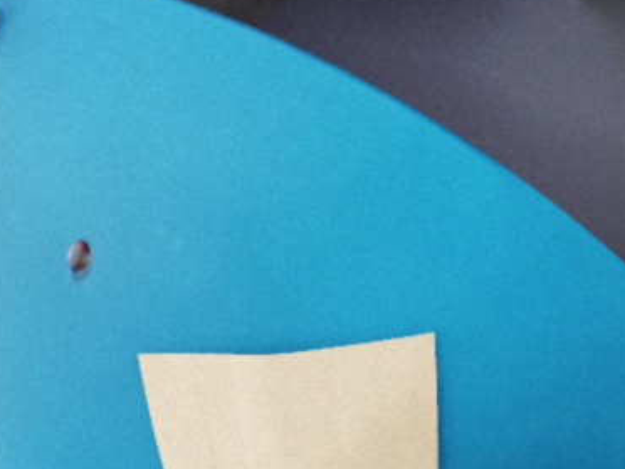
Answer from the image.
**Question:** What's the z-distance of the spot at 237,375 from the camera?
[A] 4.6 inches
[B] 8.6 inches
**Answer:** [A] 4.6 inches

**Question:** Looking at this photo, what's the depth of the thin beige sheet at 299,458?
[A] 7.7 inches
[B] 4.5 inches
[C] 22.9 inches
[D] 13.3 inches
**Answer:** [B] 4.5 inches

**Question:** what is distance of the spot at 299,459 to the camera
[A] 8.7 inches
[B] 2.3 inches
[C] 4.5 inches
**Answer:** [C] 4.5 inches

**Question:** Taking depth into account, what's the distance between the thin beige sheet at 299,458 and the spot at 219,394?
[A] 1.3 inches
[B] 2.9 inches
[C] 0.6 inches
[D] 0.3 inches
**Answer:** [A] 1.3 inches

**Question:** How far away does the spot at 308,419 sit from the point where this was shot?
[A] 11.3 inches
[B] 4.5 inches
[C] 2.9 inches
[D] 7.2 inches
**Answer:** [B] 4.5 inches

